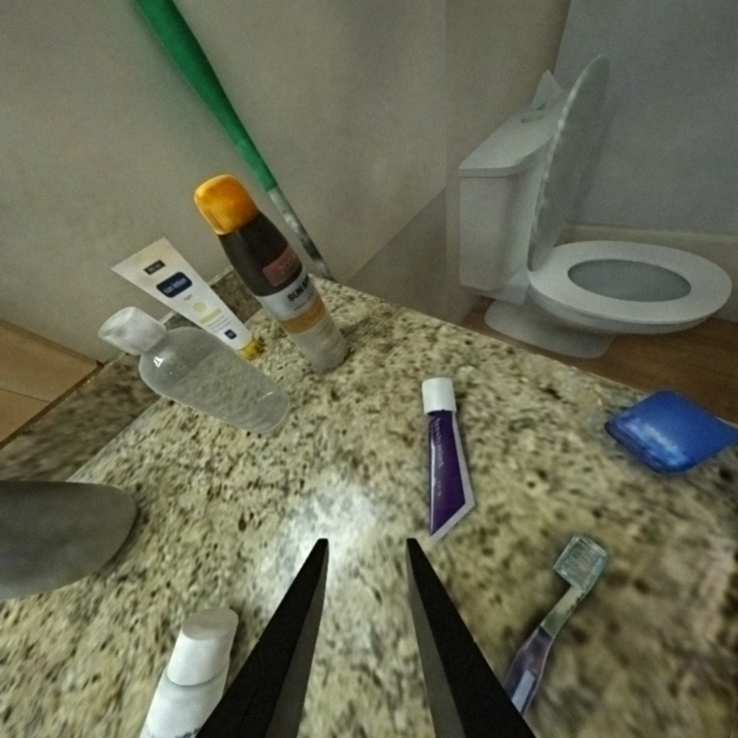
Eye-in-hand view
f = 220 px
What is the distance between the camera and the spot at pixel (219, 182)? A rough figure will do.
I'd estimate 14 centimetres.
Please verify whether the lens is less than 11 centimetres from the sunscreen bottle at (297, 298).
No
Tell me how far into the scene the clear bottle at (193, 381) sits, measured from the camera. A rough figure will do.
About 17 centimetres.
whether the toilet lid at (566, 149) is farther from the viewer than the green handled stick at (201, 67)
Yes
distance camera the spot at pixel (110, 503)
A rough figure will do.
About 23 centimetres.
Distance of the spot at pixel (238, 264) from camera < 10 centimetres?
No
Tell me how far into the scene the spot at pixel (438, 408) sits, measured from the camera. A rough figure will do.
Close to 19 centimetres.
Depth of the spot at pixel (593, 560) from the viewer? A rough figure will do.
Roughly 13 centimetres.
